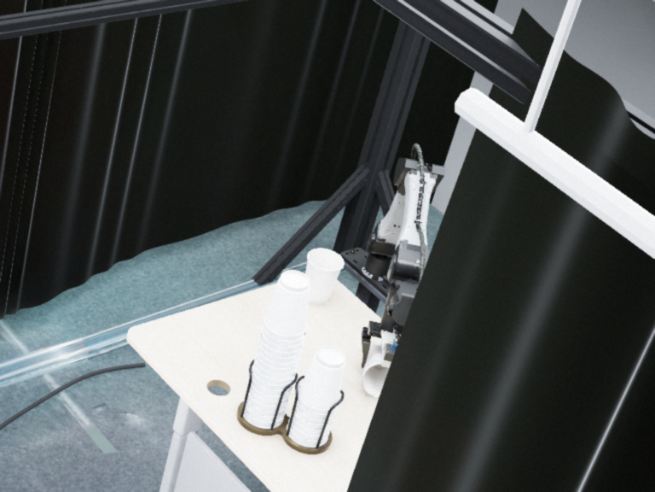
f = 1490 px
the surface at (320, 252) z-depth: 3.5 meters
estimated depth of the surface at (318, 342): 3.4 meters
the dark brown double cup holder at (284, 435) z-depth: 3.1 meters
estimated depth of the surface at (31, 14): 3.5 meters
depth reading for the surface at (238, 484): 3.4 meters
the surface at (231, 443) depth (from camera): 3.0 meters
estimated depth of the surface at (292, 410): 3.0 meters
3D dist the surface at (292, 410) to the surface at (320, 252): 0.6 meters
